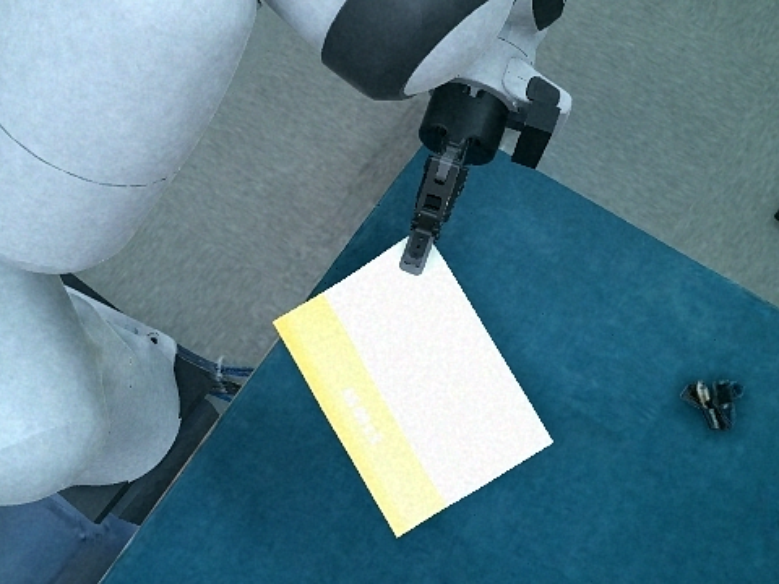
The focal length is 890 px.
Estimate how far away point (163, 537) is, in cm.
84.4
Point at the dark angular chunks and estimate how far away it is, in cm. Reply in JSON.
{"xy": [726, 391], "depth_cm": 86.9}
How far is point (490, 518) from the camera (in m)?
0.848
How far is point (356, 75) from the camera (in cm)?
39.7
